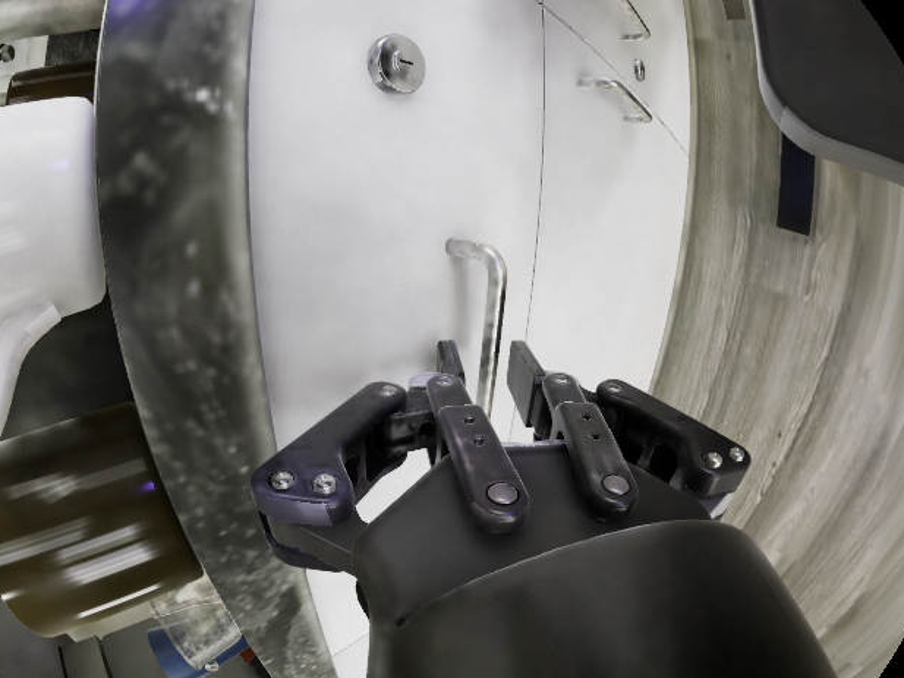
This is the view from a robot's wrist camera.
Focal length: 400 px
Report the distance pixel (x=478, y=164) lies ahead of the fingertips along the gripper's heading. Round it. 1 inch
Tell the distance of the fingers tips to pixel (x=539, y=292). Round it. 3 inches
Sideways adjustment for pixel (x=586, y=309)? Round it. right by 4 inches
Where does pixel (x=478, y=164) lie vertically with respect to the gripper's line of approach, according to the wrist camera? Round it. up by 3 inches
